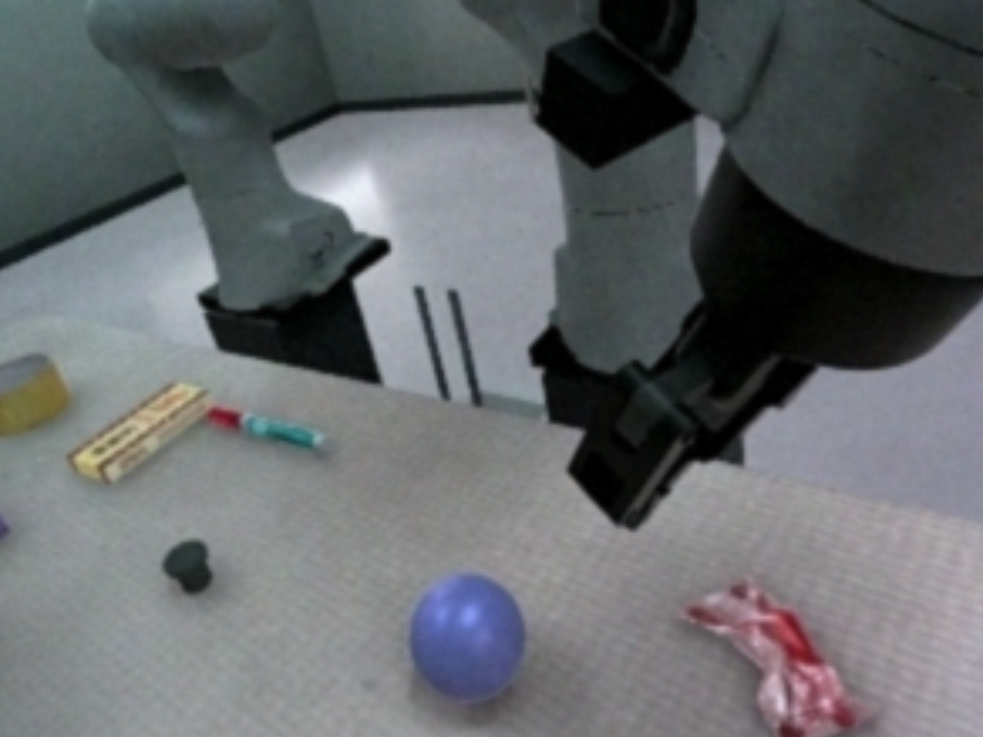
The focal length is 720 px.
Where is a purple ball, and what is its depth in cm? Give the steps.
Location: (446, 627)
Opposite edges: (407, 637), (525, 637)
Apparent span = 525 - 407 = 118 px
Real span ≈ 6.2 cm
Distance from the camera = focal length × real span / apparent span = 720 × 6.2 / 118 = 37.8 cm
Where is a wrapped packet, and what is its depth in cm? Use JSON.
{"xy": [806, 701], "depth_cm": 35.0}
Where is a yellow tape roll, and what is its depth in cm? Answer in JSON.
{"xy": [8, 412], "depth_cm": 74.6}
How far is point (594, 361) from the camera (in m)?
0.625
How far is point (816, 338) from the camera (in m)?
0.182
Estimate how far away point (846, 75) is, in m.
0.133
